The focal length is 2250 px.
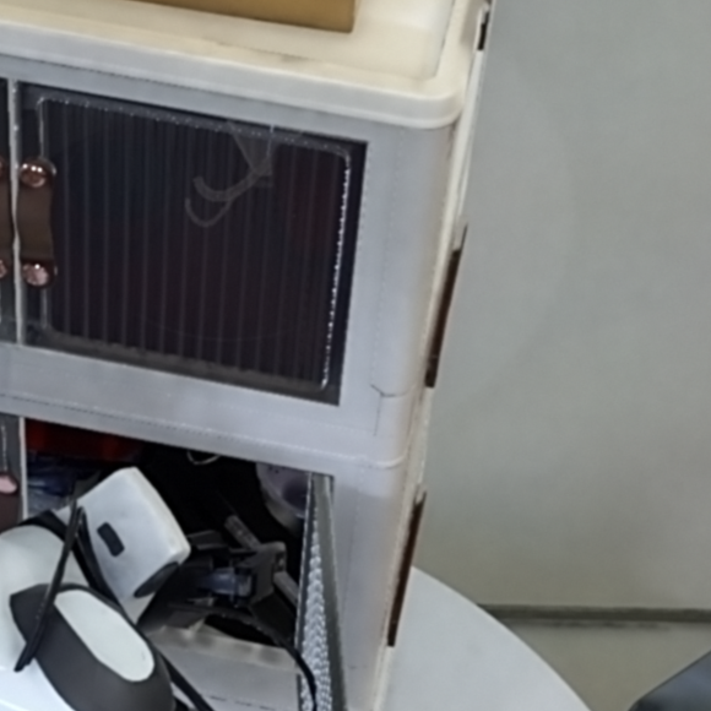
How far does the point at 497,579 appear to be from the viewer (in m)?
2.141

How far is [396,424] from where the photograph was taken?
4.373 ft

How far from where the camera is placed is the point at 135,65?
3.843ft

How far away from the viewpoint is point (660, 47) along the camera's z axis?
169.5 cm

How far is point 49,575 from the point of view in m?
1.287

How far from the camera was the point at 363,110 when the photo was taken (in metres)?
1.165

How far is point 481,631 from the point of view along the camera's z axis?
6.412 ft

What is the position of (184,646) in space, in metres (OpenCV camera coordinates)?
(-0.116, 0.197, 1.524)

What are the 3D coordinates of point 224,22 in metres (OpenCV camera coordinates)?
(-0.070, -0.177, 1.200)

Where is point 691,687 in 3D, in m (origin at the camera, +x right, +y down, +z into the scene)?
(0.144, 0.142, 0.972)

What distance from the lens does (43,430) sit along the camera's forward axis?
1.523 metres

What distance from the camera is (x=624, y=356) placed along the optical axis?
1.931m
